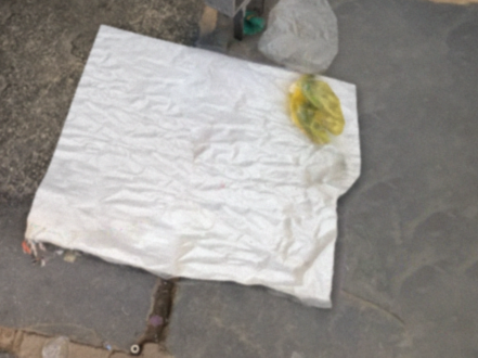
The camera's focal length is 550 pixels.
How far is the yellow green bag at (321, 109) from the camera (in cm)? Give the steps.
True size: about 6.7 cm
Opposite edges: (291, 117), (340, 105)
Size in the image = sqrt((340 - 291)^2 + (117 - 105)^2) = 50 px
Distance from the camera = focal length * true size / size in the image = 550 * 6.7 / 50 = 73.7 cm
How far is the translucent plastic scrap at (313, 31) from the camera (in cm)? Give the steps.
True size: about 10.8 cm
Opposite edges: (269, 14), (337, 41)
Size in the image = sqrt((337 - 269)^2 + (41 - 14)^2) = 73 px
Distance from the camera = focal length * true size / size in the image = 550 * 10.8 / 73 = 81.4 cm
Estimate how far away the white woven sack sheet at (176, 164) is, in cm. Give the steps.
True size: about 36.2 cm
Opposite edges: (59, 139), (336, 198)
Size in the image = sqrt((336 - 59)^2 + (198 - 139)^2) = 283 px
Distance from the camera = focal length * true size / size in the image = 550 * 36.2 / 283 = 70.4 cm
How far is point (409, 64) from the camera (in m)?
0.80
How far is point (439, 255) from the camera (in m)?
0.67
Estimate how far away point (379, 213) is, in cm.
69.4
